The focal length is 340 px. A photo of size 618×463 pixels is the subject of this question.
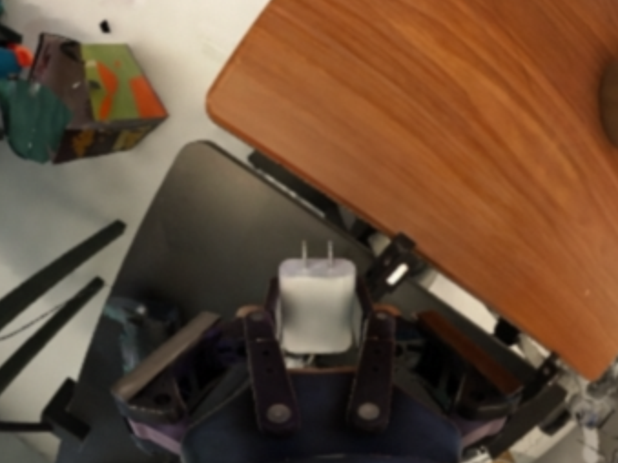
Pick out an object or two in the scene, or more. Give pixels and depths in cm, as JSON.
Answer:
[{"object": "white charger", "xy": [312, 281], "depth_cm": 16.0}]

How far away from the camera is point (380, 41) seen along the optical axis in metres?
0.20

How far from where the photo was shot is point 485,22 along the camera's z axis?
193mm

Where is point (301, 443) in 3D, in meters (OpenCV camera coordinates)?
(-0.002, 0.059, 0.080)

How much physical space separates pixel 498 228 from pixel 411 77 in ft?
0.46

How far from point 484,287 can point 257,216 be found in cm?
20.3

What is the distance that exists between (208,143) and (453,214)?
0.20m

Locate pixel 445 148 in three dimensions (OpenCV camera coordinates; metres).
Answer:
(0.100, -0.060, 0.225)

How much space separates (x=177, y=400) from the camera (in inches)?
3.67

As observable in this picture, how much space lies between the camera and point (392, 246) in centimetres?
24.2

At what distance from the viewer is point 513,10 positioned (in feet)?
0.62

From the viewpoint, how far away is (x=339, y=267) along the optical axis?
170 millimetres

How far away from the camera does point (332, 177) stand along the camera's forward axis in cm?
23.2

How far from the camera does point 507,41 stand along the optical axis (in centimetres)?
19.7

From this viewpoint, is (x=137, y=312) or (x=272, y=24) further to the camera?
(x=137, y=312)

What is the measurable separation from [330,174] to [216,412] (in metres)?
0.18

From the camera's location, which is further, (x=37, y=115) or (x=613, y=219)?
(x=37, y=115)
